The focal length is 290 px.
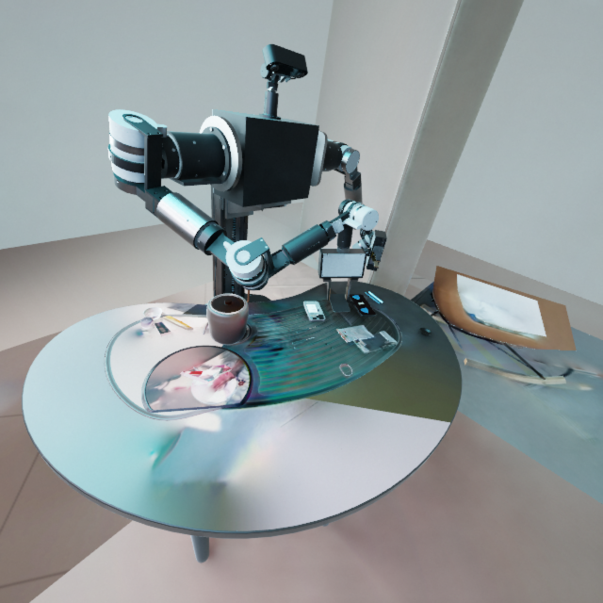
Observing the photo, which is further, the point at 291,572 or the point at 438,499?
the point at 438,499

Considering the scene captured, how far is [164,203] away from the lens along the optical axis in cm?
70.6

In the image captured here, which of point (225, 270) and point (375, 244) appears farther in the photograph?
point (225, 270)

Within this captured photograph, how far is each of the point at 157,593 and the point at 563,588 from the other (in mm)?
1382

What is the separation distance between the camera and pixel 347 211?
0.789 m

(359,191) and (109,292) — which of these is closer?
(359,191)

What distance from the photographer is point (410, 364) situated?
907mm

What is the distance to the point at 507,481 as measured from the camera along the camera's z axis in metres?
1.329

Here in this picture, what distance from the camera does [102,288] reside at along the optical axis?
207.4 centimetres

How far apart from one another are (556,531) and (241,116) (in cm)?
192.5

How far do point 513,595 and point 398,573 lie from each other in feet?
1.307

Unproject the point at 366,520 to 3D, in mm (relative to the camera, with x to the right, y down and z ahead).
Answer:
(252, 842, 1120)

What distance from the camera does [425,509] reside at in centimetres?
118.3

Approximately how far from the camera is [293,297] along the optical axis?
1125mm

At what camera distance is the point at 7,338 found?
158.7 centimetres

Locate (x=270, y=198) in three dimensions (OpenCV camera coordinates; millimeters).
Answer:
(-107, -360, 1017)

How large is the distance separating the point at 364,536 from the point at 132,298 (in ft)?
6.322
